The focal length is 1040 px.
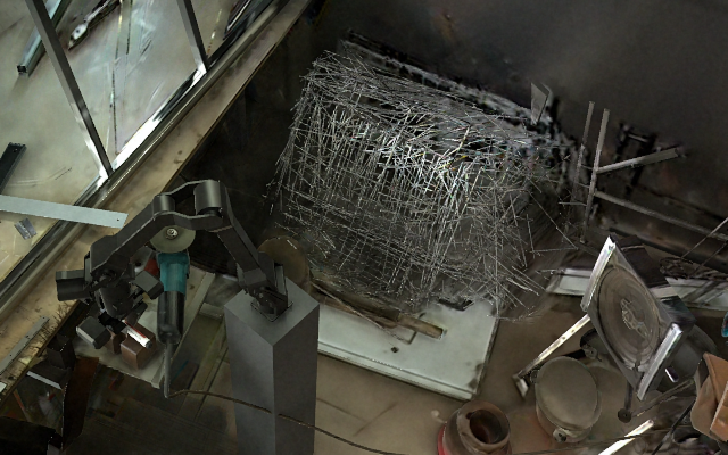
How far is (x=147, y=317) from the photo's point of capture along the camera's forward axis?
2.253m

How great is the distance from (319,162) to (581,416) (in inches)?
39.47

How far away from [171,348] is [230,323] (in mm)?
133

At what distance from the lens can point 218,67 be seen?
2.497 meters

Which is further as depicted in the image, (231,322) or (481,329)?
(481,329)

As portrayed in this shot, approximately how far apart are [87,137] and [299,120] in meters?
0.815

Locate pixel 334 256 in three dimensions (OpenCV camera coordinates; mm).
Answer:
(-87, 87, 3098)

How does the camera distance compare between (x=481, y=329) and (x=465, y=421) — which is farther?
(x=481, y=329)

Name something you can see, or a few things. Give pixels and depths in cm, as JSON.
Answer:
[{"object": "squat grey cylinder", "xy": [561, 412], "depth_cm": 272.1}]

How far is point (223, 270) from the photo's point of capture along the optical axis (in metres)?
3.047

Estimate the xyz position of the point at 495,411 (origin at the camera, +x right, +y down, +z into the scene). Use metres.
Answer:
(0.338, 0.473, 2.667)

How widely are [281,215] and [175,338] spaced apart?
920 mm

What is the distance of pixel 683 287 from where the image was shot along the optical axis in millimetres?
2959

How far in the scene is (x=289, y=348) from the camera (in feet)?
7.133

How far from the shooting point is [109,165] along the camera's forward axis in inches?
89.70

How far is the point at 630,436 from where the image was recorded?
2.490 meters

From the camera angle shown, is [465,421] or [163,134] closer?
[163,134]

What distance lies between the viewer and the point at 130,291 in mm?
2025
